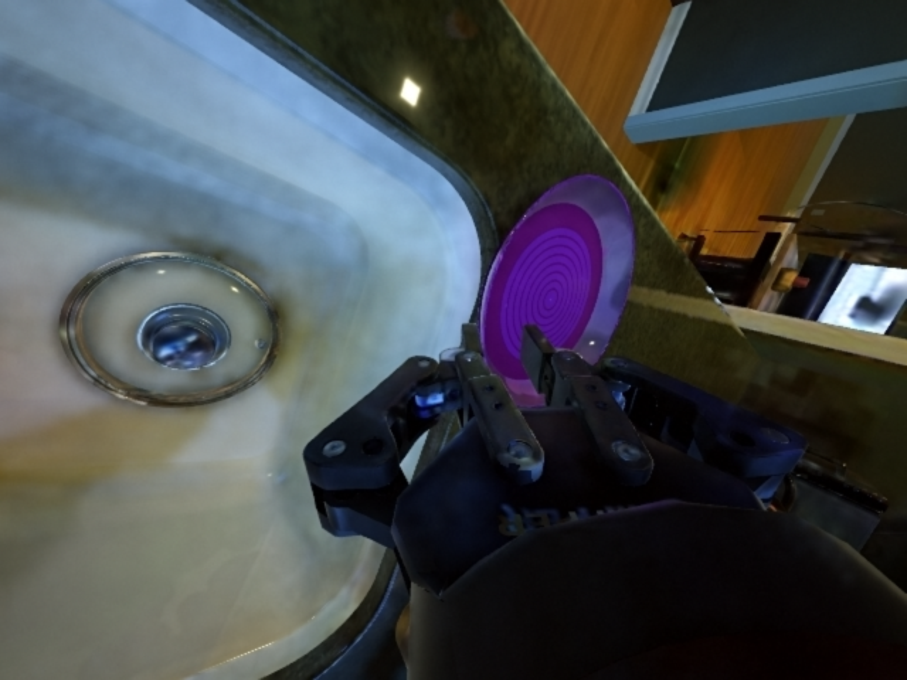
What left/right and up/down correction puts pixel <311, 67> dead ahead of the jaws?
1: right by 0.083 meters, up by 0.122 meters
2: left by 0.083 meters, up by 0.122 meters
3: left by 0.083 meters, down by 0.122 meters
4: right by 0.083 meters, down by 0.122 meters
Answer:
2: left by 0.083 meters, up by 0.122 meters
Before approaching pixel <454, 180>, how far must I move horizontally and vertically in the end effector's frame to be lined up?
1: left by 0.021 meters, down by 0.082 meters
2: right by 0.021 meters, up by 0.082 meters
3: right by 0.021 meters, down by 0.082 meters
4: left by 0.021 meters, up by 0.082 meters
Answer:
4: left by 0.021 meters, up by 0.082 meters
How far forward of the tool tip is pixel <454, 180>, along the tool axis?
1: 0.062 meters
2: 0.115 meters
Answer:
1: 0.062 meters
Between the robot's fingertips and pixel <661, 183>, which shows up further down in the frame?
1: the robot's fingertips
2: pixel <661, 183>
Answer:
1: the robot's fingertips
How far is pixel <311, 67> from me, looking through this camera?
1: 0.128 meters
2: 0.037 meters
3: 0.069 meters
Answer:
1: 0.128 meters
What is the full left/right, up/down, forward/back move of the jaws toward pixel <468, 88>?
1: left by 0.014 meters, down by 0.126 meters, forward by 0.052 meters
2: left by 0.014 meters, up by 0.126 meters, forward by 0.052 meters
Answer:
2: left by 0.014 meters, up by 0.126 meters, forward by 0.052 meters
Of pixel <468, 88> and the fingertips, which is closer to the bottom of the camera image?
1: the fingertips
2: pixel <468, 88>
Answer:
1: the fingertips
